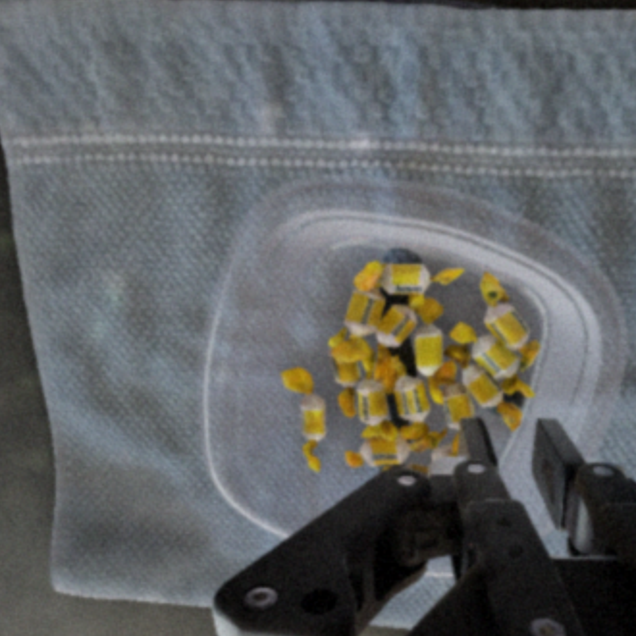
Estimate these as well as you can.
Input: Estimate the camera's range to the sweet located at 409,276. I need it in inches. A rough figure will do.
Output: about 9 inches
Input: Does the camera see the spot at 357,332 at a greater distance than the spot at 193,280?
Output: no
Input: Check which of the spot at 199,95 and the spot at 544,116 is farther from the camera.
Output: the spot at 199,95
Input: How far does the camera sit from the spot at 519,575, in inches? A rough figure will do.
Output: about 3 inches
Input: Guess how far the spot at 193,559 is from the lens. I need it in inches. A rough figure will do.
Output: about 12 inches
